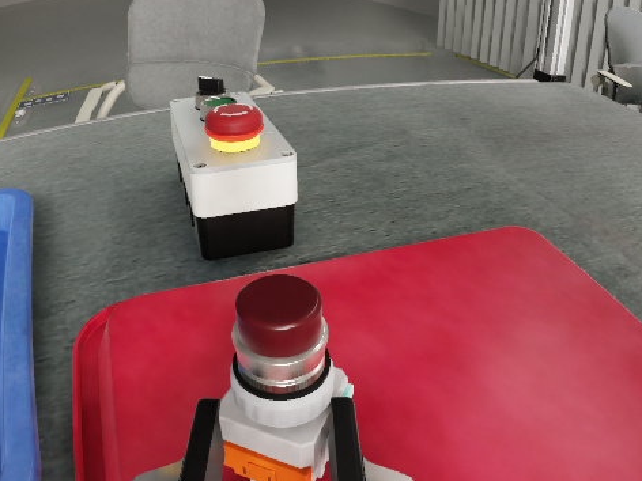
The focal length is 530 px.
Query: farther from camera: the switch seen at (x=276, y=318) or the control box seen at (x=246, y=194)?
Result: control box
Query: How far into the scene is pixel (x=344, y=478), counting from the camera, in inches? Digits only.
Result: 4.4
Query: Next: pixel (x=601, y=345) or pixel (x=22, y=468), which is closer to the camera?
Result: pixel (x=22, y=468)
